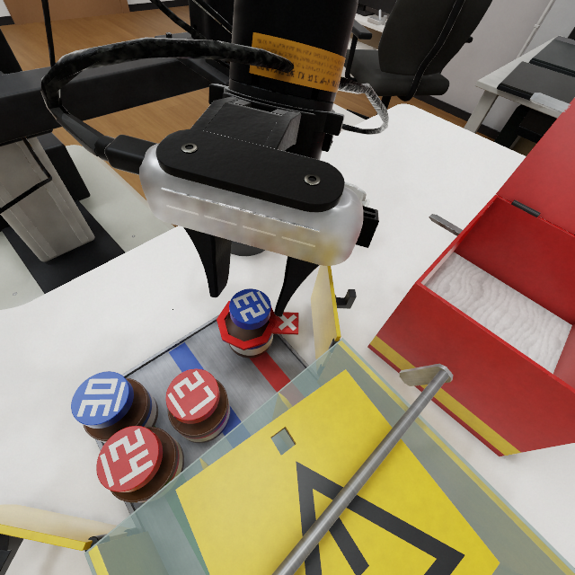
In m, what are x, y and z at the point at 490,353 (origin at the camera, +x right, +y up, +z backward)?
(0.134, -0.044, -0.199)

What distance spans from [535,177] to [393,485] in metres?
0.284

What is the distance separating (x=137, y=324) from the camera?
0.288 metres

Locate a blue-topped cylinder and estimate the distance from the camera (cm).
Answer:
(254,314), 23.3 cm

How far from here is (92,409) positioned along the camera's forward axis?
183 mm

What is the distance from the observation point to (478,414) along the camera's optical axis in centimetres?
23.9

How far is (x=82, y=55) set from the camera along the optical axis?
0.323 ft

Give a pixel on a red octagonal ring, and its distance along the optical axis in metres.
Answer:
[283, 323], 0.254 metres

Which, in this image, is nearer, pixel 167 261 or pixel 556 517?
pixel 556 517

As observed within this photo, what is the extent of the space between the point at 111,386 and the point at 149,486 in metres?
0.065

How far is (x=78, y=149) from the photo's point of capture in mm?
980

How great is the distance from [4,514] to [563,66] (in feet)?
6.602

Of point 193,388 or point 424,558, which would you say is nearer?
point 424,558

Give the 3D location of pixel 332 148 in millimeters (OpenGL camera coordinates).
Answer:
(77, 237, -511)

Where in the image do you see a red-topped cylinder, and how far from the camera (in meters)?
(130, 453), 0.172 meters

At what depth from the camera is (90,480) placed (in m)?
0.215

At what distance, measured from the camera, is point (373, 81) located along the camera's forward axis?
1516 mm

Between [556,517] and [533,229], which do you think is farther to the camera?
[533,229]

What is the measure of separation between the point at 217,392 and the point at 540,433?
22.2cm

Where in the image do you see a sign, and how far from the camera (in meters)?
(231, 501), 0.138 meters

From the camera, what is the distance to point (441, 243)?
0.397m
